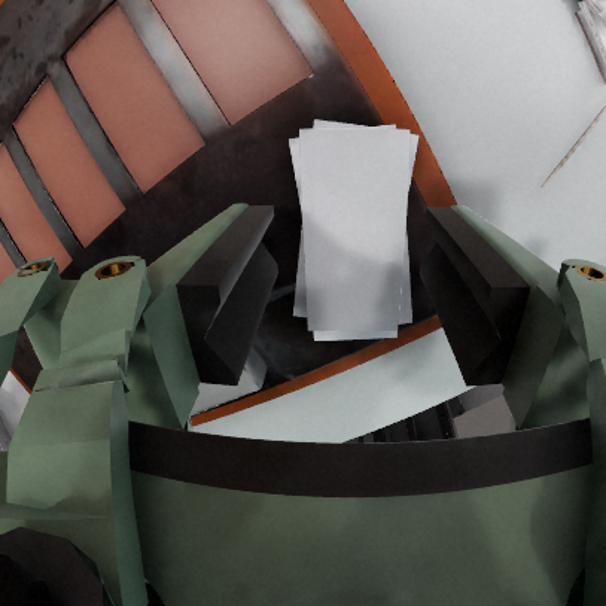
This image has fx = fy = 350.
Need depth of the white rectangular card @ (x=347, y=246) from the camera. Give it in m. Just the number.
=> 0.119
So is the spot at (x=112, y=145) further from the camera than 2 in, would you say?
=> yes
